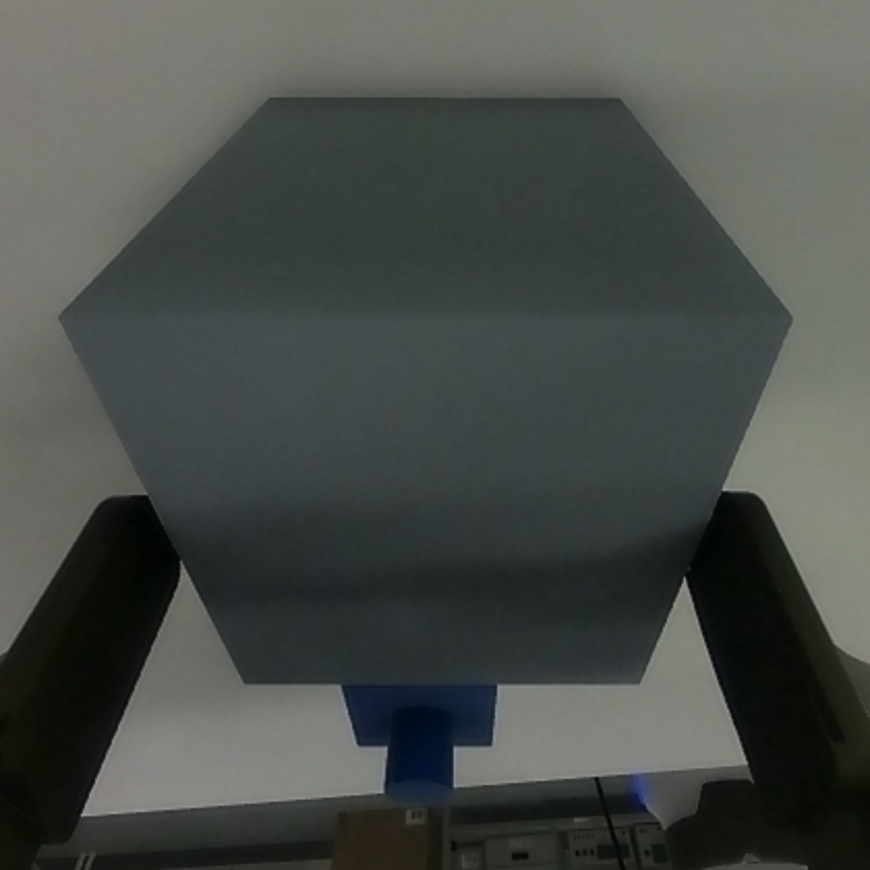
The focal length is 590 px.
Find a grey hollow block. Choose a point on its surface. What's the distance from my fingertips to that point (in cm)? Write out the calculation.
Where the fingertips would meet: at (433, 471), depth ≈ 10.6 cm
Grey hollow block: at (508, 400), depth ≈ 7.1 cm
Forward = object depth − fingertip depth = 7.1 − 10.6 = -3.5 cm
Right of the fingertips ≈ 1.1 cm
Down from the fingertips ≈ -1.5 cm
Straight-line distance = √(forward² + right² + down²) = √((-3.5)² + 1.1² + (-1.5)²) = 4.0 cm
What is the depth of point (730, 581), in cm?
8.3
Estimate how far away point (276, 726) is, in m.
0.356
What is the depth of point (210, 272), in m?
0.071
